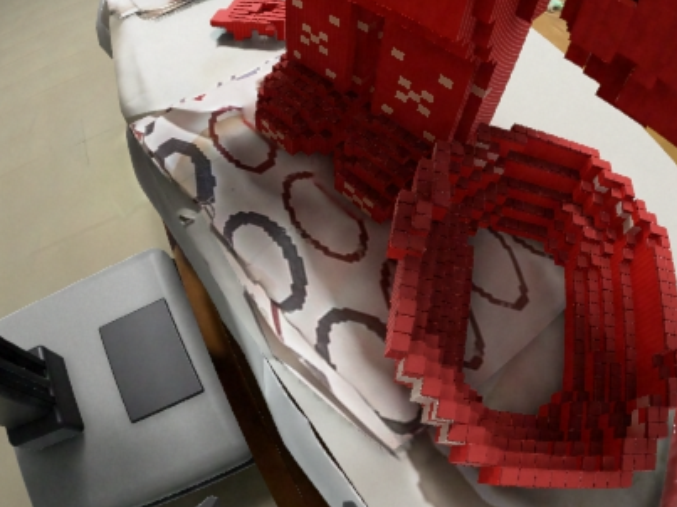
From the lens, pixel <17, 355> is about 50.4cm away.
Between pixel <165, 412> and pixel <335, 247>, the one that comes first in depth is pixel <335, 247>.
The estimated depth of pixel <600, 232> from the camera is 21.2cm.
Pixel <200, 422> sits 65.4cm from the camera.
